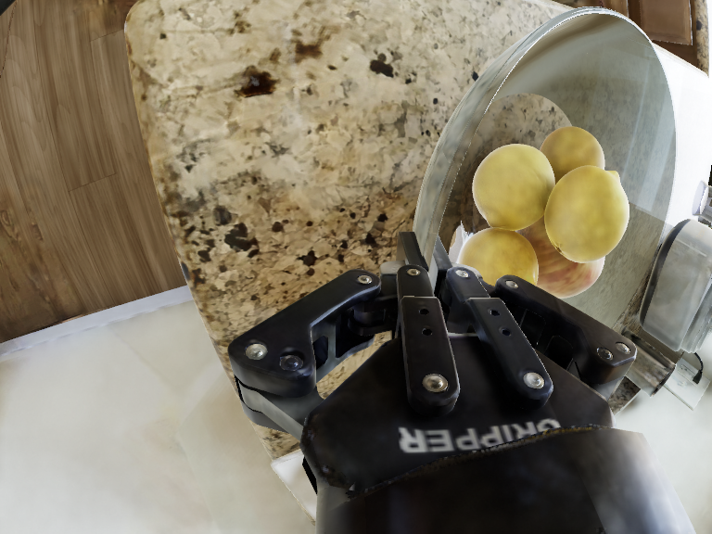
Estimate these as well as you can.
The distance from the camera to the yellow lemon at (510,182) is 20.3cm.
The range from the camera to point (260,431) is 30.1cm.
The Euclidean distance from point (131,290) to the yellow lemon at (510,182) measures 124.4cm.
The 3D distance between point (367,455) and point (629,361) comes to 8.5cm.
Along the camera's viewing axis, point (629,361) is 8.3cm out.
Between point (129,191) and point (619,368), the one closer to the camera is point (619,368).
When point (131,290) and point (342,109) are compared by distance to the camera, the closer is point (342,109).
The direct distance between point (260,431) and point (129,191) works out to 96.4cm.
